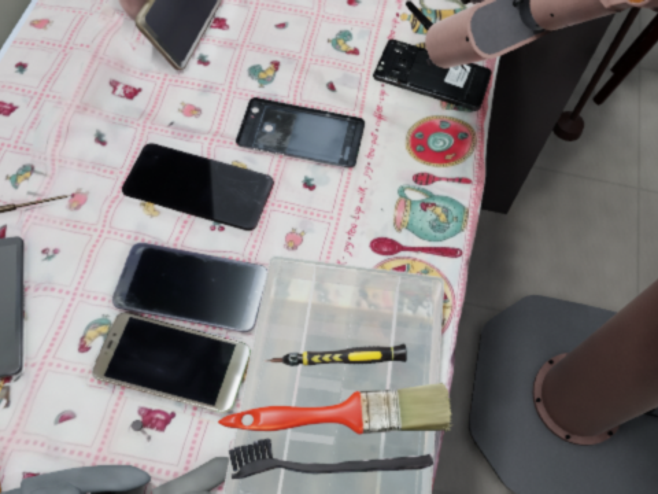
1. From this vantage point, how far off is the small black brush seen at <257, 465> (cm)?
57.3 centimetres
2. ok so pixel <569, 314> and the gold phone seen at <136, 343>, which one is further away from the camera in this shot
pixel <569, 314>
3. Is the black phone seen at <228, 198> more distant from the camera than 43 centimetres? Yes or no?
yes
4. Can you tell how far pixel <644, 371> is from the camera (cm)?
102.8 centimetres
